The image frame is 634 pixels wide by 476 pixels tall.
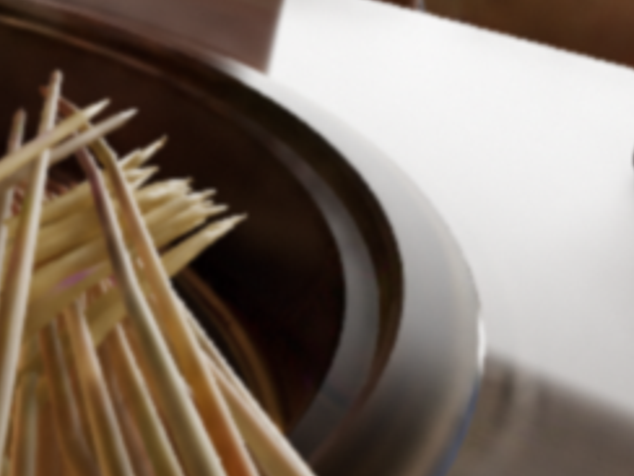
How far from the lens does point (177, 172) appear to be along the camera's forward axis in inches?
13.31

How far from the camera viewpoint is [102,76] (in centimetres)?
35.6

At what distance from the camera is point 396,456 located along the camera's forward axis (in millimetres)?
163

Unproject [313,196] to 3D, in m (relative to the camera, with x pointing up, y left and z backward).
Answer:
(0.010, 0.001, -0.275)

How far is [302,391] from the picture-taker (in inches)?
9.84

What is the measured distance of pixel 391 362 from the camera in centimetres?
18.8

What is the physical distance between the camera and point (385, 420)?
0.17 meters

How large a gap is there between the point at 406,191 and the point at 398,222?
2.2cm

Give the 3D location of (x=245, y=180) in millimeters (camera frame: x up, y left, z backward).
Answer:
(16, 20, -309)

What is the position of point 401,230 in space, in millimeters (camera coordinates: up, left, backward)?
(2, -17, -244)

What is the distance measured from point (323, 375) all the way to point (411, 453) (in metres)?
0.04

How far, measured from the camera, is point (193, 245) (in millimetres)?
196

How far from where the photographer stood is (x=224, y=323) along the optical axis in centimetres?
31.4

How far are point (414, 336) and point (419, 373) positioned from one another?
0.49 inches

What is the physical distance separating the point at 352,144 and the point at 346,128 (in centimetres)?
1.4

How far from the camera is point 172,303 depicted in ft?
0.43
